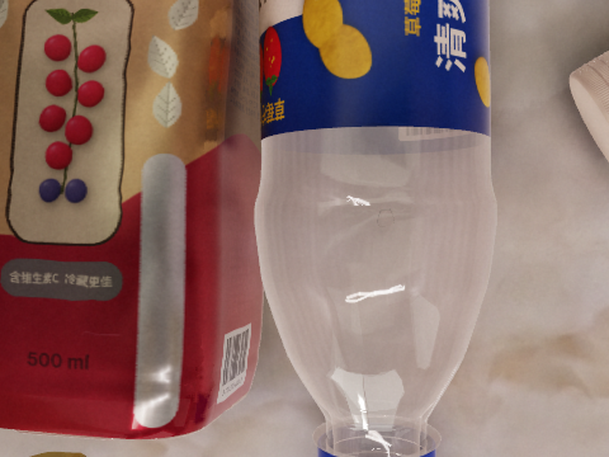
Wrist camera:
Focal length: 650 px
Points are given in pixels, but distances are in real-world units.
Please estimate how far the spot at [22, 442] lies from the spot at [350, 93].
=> about 16.6 cm
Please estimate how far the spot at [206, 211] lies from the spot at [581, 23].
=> about 12.2 cm
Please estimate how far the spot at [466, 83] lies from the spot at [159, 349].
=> about 8.9 cm
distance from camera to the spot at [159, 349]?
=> about 14.1 cm
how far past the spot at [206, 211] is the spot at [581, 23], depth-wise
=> about 3.7 cm
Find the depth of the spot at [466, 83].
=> about 14.2 cm
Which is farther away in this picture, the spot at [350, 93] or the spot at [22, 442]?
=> the spot at [22, 442]
